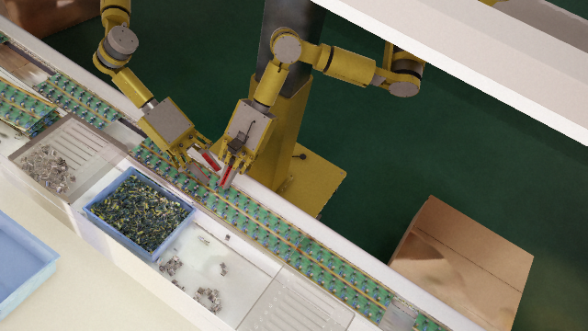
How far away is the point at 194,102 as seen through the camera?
228.9cm

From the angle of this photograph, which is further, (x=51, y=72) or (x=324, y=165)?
(x=324, y=165)

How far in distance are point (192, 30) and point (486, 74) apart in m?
2.446

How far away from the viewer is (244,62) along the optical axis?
2533mm

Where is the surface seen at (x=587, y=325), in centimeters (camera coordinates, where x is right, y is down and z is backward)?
(124.2, 67.4, -191.0)

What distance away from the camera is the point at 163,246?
976 mm

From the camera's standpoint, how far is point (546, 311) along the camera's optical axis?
75.43 inches

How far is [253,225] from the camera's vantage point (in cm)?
107.9

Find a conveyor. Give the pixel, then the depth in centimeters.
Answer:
(239, 182), 114.4 centimeters

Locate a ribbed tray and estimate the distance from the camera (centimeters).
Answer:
(64,138), 109.7 centimeters

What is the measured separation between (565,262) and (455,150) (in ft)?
2.403

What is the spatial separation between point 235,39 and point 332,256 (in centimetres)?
190.4

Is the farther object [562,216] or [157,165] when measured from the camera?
[562,216]

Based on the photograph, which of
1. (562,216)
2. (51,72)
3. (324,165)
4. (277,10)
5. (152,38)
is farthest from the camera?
(152,38)

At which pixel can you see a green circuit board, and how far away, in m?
(53, 87), 1.234 m

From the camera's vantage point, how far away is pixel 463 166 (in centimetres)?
234.0

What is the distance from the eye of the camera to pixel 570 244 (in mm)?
2155

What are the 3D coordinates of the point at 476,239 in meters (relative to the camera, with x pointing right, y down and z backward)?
(0.740, 0.300, -1.833)

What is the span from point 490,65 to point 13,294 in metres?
0.968

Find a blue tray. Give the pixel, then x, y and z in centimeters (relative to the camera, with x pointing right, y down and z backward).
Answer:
[122,177], at (-39.7, 2.9, -104.7)

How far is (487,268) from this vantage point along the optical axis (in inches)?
69.20
